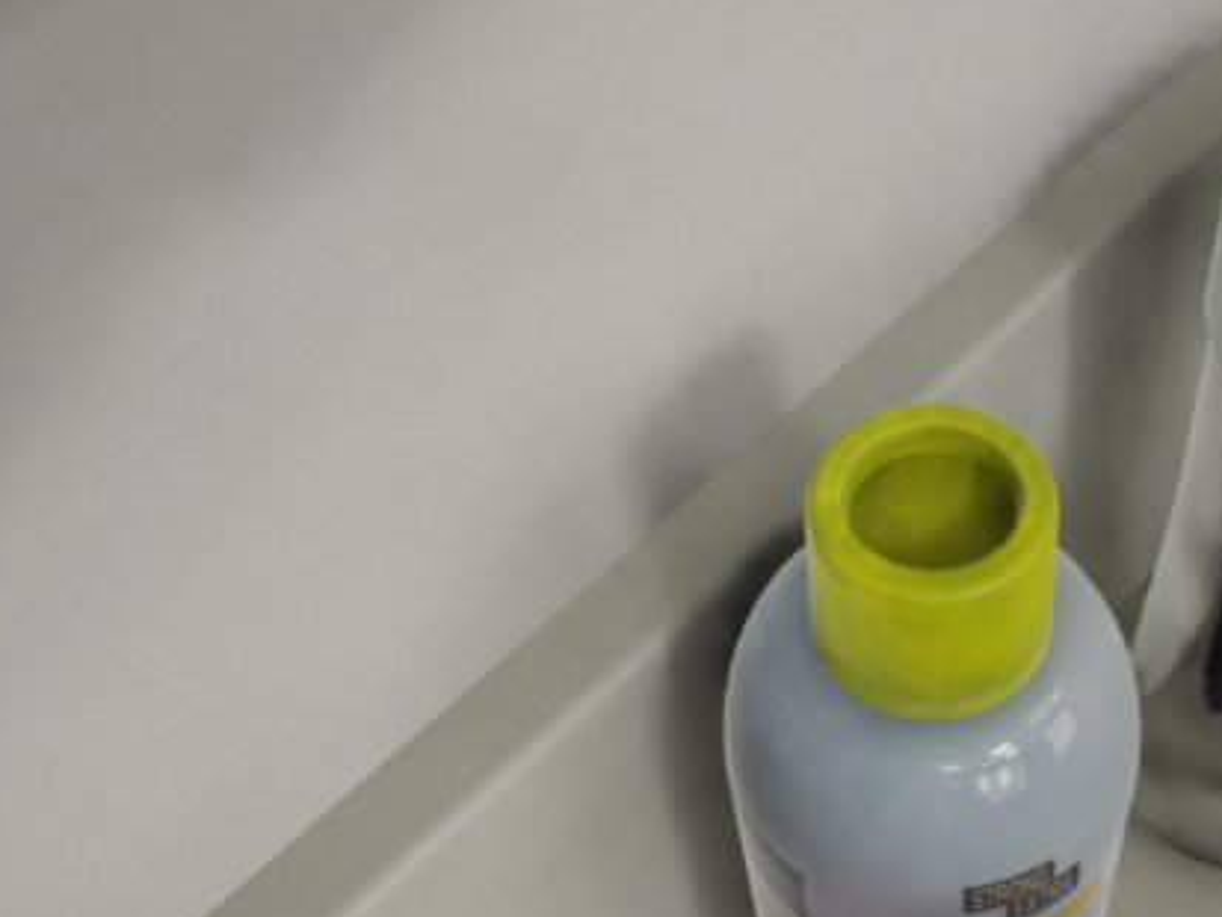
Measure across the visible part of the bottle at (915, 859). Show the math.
Actual span: about 5.6 cm
Edge pixels: (745, 859), (1117, 859)
Span in the image = 1117 - 745 = 372 px
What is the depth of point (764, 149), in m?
0.23
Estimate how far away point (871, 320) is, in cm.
27.7
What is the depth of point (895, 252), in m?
0.27
